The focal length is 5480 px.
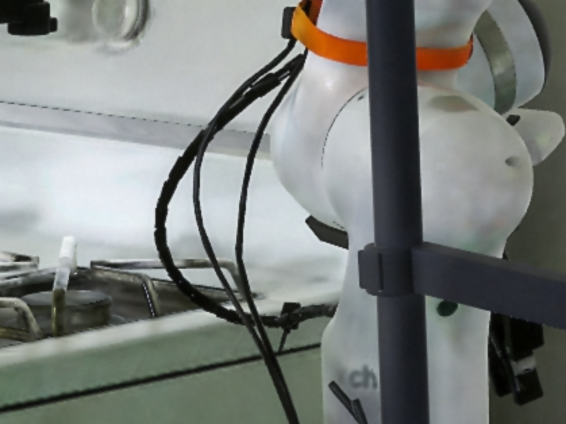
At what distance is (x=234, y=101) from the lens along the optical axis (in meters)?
3.685

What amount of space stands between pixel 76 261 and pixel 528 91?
2.106 feet

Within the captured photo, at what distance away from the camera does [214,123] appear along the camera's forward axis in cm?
368.9

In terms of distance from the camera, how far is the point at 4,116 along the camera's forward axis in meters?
4.635

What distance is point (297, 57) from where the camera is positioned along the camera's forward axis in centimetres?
382.8

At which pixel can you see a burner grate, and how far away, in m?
[60,278], 4.251 m

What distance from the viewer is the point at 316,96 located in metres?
3.604

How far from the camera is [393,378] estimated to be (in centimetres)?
328.4

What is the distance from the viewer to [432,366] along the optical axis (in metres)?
3.568

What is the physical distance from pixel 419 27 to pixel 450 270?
0.369 meters

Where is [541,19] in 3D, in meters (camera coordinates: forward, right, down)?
(3.944, 0.186, -0.138)

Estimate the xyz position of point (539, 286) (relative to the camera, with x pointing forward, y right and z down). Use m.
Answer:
(3.166, 0.148, 0.043)

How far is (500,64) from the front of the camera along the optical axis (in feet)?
12.843
